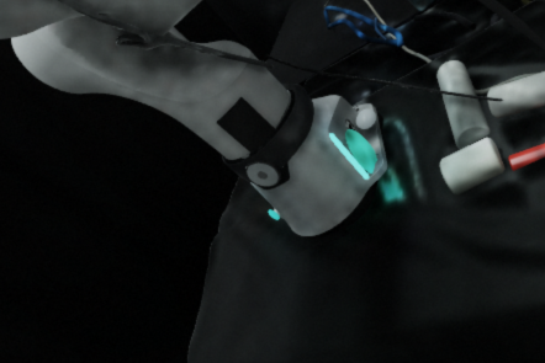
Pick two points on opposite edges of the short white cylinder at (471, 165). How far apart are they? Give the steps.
True size: about 5.9 cm
Edge pixels: (444, 179), (499, 152)
Size in the image = sqrt((499 - 444)^2 + (179 - 152)^2) = 61 px
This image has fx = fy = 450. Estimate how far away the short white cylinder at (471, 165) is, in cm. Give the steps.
Depth = focal length * true size / size in the image = 450 * 5.9 / 61 = 43.5 cm
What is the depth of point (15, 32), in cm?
33.3
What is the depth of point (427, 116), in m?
0.598
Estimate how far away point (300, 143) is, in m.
0.511
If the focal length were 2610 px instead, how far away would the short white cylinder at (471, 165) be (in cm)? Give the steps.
Depth = focal length * true size / size in the image = 2610 * 5.9 / 61 = 252.4 cm
